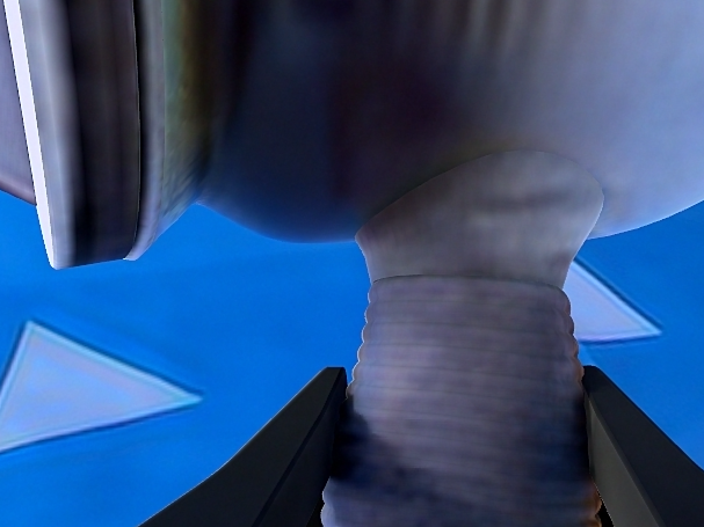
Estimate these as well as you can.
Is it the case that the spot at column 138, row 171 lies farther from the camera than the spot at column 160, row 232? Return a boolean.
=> False
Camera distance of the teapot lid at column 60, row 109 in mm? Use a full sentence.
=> The teapot lid at column 60, row 109 has a depth from the camera of 73mm.
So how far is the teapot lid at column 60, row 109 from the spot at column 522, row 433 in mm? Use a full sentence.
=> Measured in 3D, the distance from the teapot lid at column 60, row 109 to the spot at column 522, row 433 is 59mm.
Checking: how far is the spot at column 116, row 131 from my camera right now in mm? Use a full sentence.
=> The camera sees the spot at column 116, row 131 at a depth of 77mm.
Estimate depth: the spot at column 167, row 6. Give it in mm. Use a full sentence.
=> The camera depth at the spot at column 167, row 6 is 75mm.
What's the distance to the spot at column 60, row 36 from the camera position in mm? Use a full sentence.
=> The camera is separated from the spot at column 60, row 36 by 69mm.
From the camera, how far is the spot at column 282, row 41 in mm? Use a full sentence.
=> From where the picture was taken, the spot at column 282, row 41 is about 84mm away.
